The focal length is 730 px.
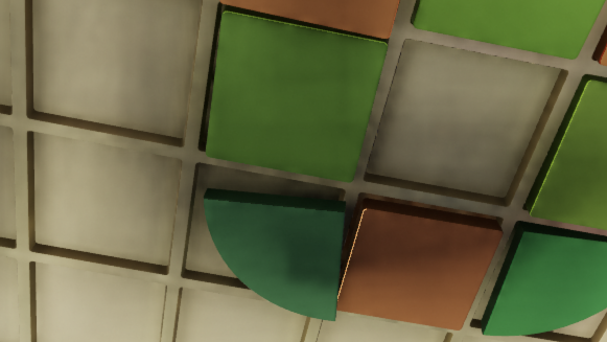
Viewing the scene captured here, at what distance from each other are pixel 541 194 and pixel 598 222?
0.041 feet

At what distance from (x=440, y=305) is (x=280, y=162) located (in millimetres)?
44

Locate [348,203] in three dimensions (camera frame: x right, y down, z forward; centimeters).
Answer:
(0.8, 0.6, 13.1)

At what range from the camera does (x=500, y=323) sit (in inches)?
5.63

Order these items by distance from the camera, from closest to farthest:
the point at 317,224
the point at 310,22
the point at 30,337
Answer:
the point at 310,22 < the point at 317,224 < the point at 30,337

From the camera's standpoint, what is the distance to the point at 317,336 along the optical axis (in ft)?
0.487

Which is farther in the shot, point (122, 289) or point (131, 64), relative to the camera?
point (122, 289)

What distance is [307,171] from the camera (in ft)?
0.411

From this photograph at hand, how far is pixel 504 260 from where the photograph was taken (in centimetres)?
14.0

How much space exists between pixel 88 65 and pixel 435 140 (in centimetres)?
6.0

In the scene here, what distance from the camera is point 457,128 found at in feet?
0.410

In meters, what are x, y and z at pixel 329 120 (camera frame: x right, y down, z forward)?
(0.004, -0.008, 0.120)

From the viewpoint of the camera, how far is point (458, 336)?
14.7 cm

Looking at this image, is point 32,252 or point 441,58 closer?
point 441,58

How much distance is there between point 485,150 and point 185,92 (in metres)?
0.052

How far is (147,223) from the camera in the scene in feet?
0.449

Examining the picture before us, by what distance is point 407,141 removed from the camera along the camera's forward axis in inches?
4.98

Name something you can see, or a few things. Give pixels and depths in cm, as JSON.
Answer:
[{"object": "green quarter round tile", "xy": [280, 260], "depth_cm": 13.4}]
